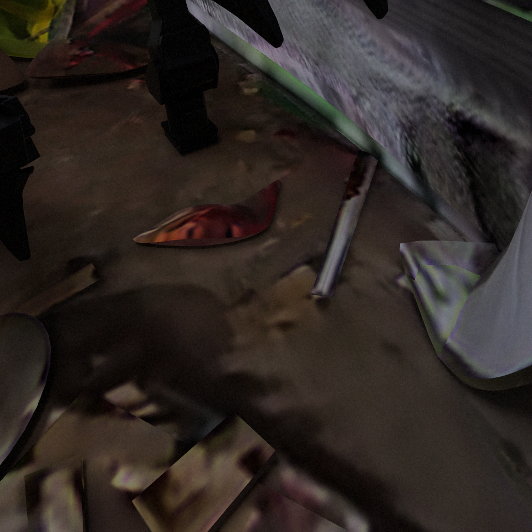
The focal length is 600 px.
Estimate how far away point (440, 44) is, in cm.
62.0
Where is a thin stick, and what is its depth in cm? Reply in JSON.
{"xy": [347, 229], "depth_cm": 70.4}
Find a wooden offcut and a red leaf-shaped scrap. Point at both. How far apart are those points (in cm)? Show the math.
Wooden offcut: pixel (206, 489), depth ≈ 46.4 cm
Red leaf-shaped scrap: pixel (253, 209), depth ≈ 71.7 cm
Gap across the image ≈ 24.4 cm
Depth gap = 71.7 − 46.4 = 25.3 cm
Total distance = √(gap across the image² + depth gap²) = √(24.4² + 25.3²) = 35.1 cm
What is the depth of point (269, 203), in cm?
73.3
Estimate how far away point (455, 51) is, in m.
0.60
